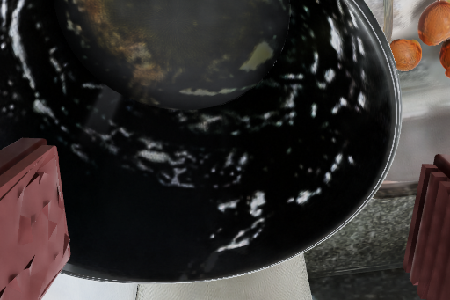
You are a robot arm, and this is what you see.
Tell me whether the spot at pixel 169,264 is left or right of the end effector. left
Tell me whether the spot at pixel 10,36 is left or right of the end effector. left
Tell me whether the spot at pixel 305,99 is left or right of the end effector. right
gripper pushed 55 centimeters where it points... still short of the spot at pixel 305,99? no
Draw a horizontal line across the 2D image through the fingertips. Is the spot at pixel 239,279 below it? yes
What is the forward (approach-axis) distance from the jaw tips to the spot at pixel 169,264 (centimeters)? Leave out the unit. 19.1
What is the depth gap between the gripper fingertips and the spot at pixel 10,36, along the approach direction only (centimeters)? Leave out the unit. 21.6
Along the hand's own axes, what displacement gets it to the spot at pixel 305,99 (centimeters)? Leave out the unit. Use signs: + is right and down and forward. 3.8, 3.2, 24.2
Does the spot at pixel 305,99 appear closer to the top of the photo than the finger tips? yes
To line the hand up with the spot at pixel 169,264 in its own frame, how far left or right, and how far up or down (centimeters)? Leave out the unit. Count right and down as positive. -5.4, 12.8
